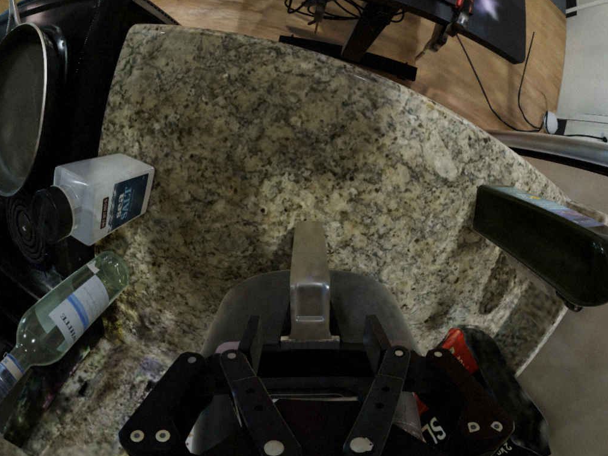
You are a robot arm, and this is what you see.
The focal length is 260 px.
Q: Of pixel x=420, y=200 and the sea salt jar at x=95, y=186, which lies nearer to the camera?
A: sea salt jar at x=95, y=186
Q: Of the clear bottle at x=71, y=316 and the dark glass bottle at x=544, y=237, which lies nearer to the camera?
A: dark glass bottle
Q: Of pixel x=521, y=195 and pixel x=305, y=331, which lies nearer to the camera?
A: pixel x=305, y=331
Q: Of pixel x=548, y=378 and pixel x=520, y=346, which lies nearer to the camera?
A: pixel x=548, y=378
